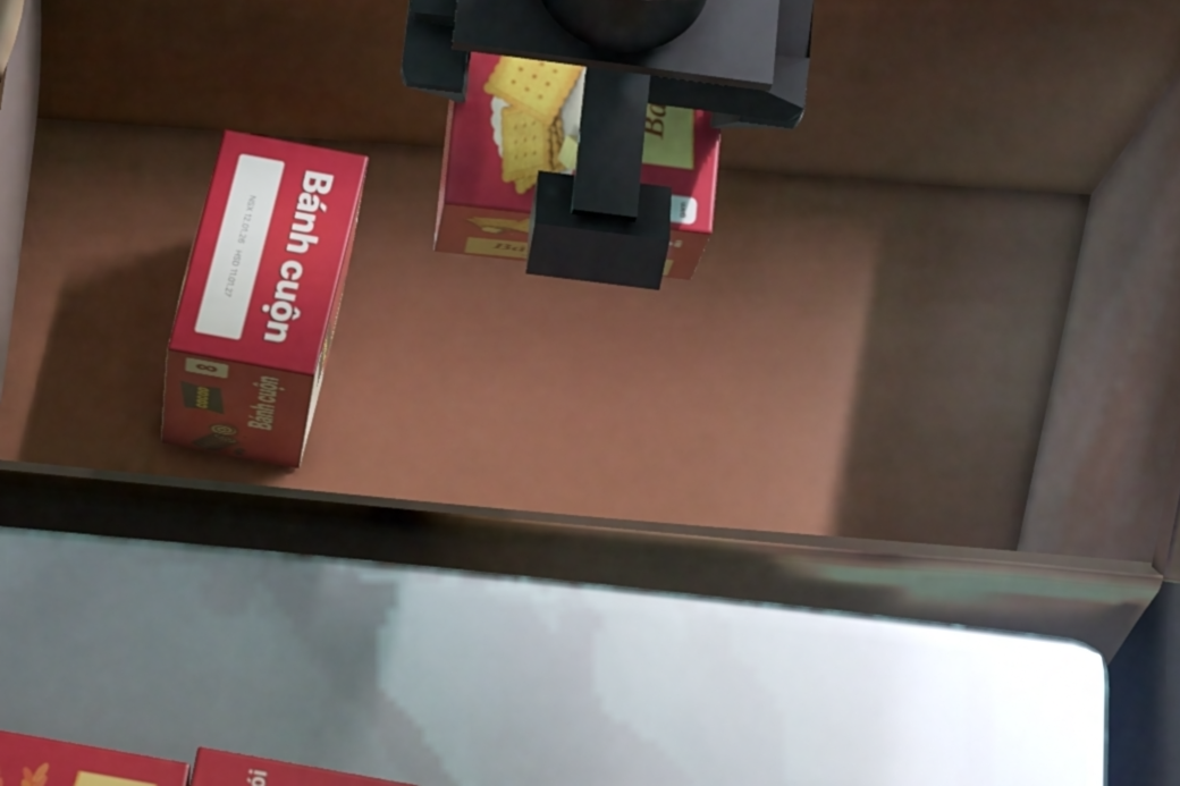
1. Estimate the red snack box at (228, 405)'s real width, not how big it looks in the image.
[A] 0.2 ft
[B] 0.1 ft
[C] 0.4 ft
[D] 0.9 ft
A
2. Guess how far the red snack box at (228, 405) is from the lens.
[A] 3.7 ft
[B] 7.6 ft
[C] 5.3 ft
C
